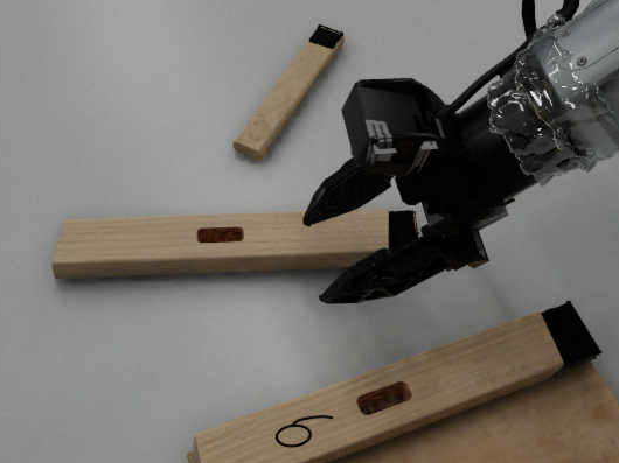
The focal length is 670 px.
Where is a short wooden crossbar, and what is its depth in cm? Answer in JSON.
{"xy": [318, 55], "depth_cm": 51.4}
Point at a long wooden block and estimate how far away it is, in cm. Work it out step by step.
Pixel: (229, 244)
Edge pixels: (233, 213), (236, 271)
Size in the image = sqrt((236 - 233)^2 + (271 - 213)^2) = 58 px
Actual size ≈ 3.8 cm
Distance = focal length * actual size / size in the image = 670 * 3.8 / 58 = 43.9 cm
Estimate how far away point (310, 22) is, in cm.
54.8
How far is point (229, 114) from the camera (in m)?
0.50
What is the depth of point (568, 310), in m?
0.39
